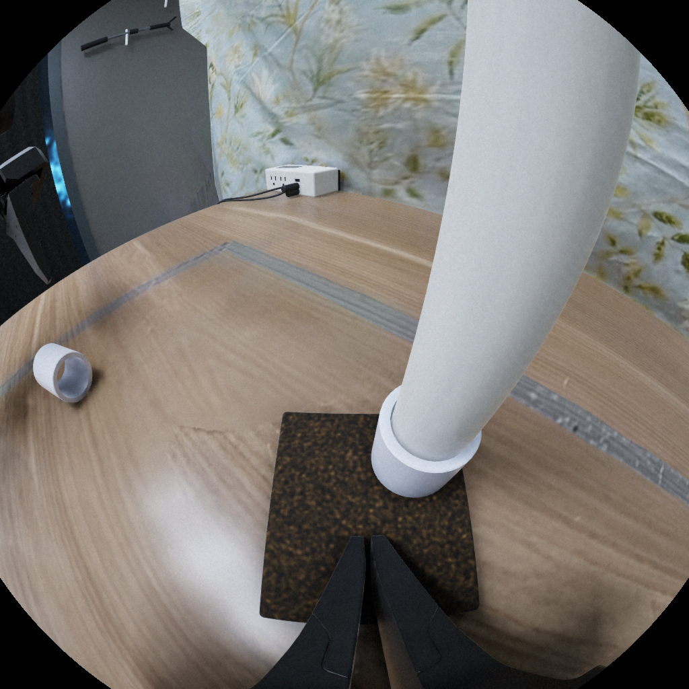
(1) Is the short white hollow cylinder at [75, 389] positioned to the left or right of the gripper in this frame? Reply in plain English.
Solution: Compared with the jaws, the short white hollow cylinder at [75, 389] is off to the left.
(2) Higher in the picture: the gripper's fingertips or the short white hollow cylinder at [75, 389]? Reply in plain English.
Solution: The short white hollow cylinder at [75, 389] is higher in the picture.
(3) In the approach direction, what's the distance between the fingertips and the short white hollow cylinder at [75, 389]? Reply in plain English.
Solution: Along where the gripper points, the separation between its tips and the short white hollow cylinder at [75, 389] is 6.0 cm.
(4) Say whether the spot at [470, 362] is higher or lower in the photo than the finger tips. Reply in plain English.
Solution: The spot at [470, 362] is higher in the photo.
